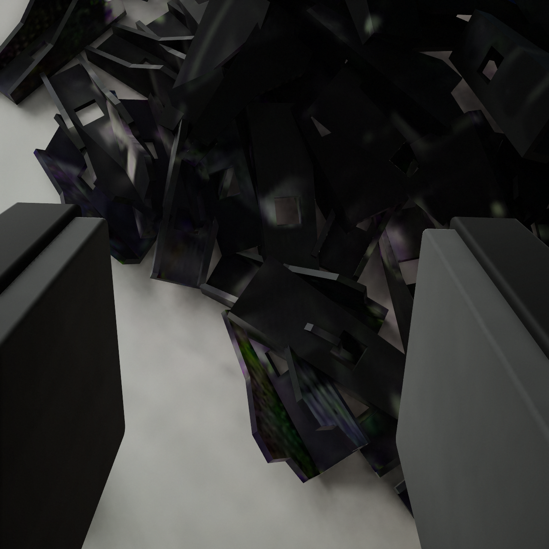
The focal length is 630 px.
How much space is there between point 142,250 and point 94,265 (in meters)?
0.110

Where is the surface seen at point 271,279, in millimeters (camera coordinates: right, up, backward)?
(-1, -1, -147)

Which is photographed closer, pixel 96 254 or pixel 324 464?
pixel 96 254

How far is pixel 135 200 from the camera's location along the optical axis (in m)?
0.158

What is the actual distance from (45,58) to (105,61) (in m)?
0.018

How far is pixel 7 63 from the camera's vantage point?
0.632 ft

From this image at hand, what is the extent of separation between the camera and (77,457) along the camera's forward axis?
2.19 inches

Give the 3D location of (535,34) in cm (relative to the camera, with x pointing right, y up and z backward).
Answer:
(6.5, 6.0, -15.6)

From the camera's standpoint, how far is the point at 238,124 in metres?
0.160

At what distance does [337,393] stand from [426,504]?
0.088m

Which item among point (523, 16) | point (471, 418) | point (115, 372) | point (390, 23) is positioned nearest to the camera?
point (471, 418)

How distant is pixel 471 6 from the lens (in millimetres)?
163

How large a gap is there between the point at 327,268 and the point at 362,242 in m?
0.012

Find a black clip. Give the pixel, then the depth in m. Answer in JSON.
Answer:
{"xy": [280, 177], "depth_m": 0.160}

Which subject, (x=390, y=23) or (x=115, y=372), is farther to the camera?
(x=390, y=23)

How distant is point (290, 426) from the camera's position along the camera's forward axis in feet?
0.488

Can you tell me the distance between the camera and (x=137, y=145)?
0.162 meters

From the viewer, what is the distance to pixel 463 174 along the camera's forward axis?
0.148 metres
